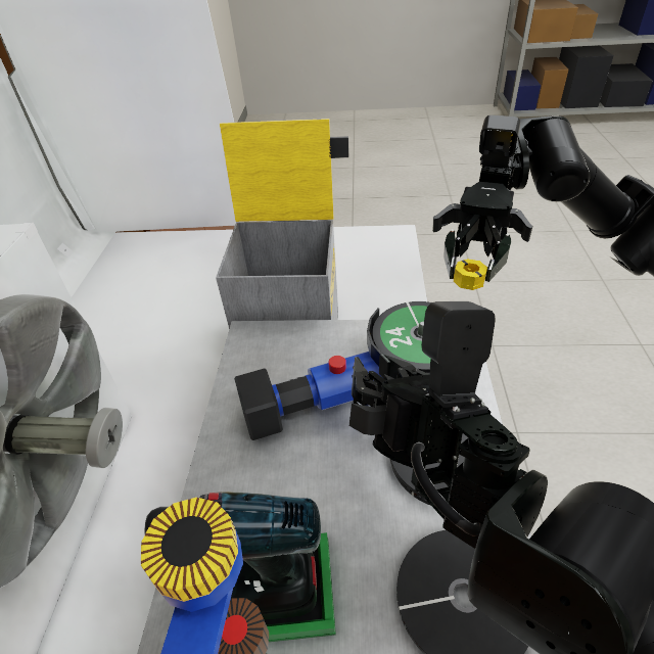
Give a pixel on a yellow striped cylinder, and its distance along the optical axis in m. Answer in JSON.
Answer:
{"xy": [179, 553], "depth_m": 0.246}

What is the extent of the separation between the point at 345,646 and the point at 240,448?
272 millimetres

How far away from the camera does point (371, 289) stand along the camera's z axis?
1.146m

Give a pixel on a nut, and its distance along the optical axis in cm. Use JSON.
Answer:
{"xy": [467, 270], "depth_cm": 70.2}

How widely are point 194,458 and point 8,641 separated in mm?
291

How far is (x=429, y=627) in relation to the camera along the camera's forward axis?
1.610 feet

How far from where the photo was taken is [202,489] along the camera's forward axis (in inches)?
24.61

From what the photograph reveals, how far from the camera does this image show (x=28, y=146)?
47.15 inches

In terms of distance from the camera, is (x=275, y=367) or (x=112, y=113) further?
(x=112, y=113)

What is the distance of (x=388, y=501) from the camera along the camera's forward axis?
59.9 centimetres

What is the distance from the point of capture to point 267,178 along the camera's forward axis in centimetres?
90.4

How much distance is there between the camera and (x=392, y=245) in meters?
1.275

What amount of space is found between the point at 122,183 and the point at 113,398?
70.7 cm

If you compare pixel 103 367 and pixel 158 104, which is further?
pixel 158 104

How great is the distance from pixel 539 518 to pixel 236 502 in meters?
1.437

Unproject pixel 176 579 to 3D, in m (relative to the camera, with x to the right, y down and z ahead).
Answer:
(-0.073, 0.122, 0.236)

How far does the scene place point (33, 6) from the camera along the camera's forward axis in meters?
1.018

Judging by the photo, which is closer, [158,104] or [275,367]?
[275,367]

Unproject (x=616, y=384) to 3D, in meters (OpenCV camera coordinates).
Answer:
(1.139, 0.227, 1.928)

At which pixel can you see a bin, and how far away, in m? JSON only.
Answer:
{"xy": [280, 160], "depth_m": 0.884}
